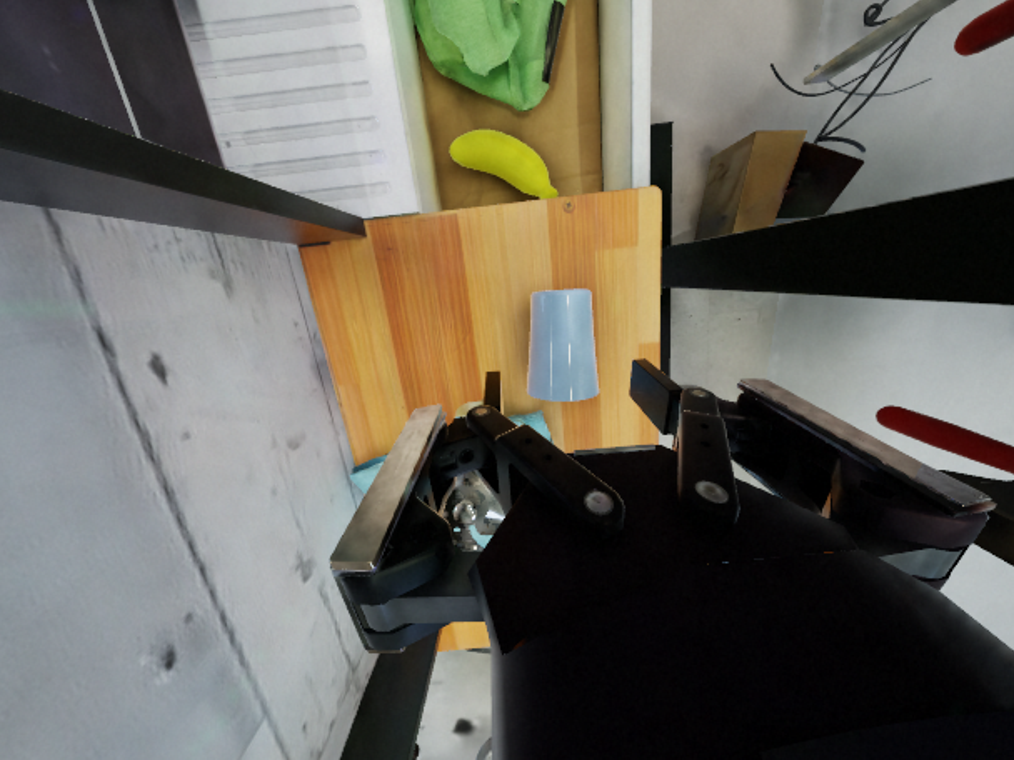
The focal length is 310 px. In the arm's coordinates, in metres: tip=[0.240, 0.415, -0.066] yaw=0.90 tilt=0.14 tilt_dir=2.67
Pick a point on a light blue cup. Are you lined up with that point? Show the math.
Light blue cup: at (561, 360)
Spot straight below the gripper: (557, 364)
Gap right in the picture ≈ 0.002 m
Gap up in the picture ≈ 0.003 m
Picture right, in the arm's axes = (cos(yaw), sin(yaw)) = (cos(0.90), sin(0.90)) = (0.622, 0.783)
Picture up, in the arm's axes = (-sin(yaw), cos(yaw)) = (-0.783, 0.622)
Move = gap right × picture right + gap up × picture up = 0.002 × (0.622, 0.783) + 0.003 × (-0.783, 0.622) = (-0.001, 0.003) m
New position = tip + move = (0.240, 0.415) + (-0.001, 0.003) = (0.239, 0.418) m
Distance to move = √((-0.001)² + 0.003²) = 0.003 m
Lined up (within 0.02 m)? 0.003 < 0.02, so yes
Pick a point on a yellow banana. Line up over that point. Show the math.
Yellow banana: at (472, 149)
Spot straight below the gripper: (557, 364)
Gap right in the picture ≈ -0.047 m
Gap up in the picture ≈ 0.156 m
Picture right, in the arm's axes = (cos(yaw), sin(yaw)) = (cos(0.90), sin(0.90)) = (0.622, 0.783)
Picture up, in the arm's axes = (-sin(yaw), cos(yaw)) = (-0.783, 0.622)
Move = gap right × picture right + gap up × picture up = -0.047 × (0.622, 0.783) + 0.156 × (-0.783, 0.622) = (-0.151, 0.060) m
New position = tip + move = (0.240, 0.415) + (-0.151, 0.060) = (0.089, 0.475) m
Distance to move = √((-0.151)² + 0.060²) = 0.162 m
Lined up already (within 0.02 m)? 0.162 ≥ 0.02, so no
